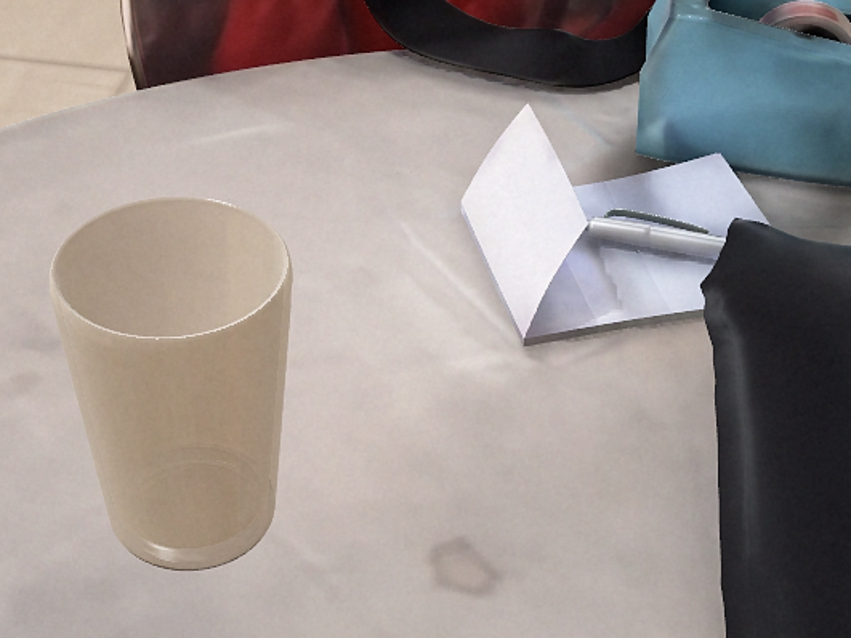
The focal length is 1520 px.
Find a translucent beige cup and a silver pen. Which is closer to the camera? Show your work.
Translucent beige cup: pixel (202, 435), depth ≈ 42.9 cm
Silver pen: pixel (709, 246), depth ≈ 58.1 cm
Comparison: 42.9 < 58.1
Closer to the camera: translucent beige cup
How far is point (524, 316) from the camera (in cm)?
55.5
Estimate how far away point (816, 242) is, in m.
0.542
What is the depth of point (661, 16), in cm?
64.8
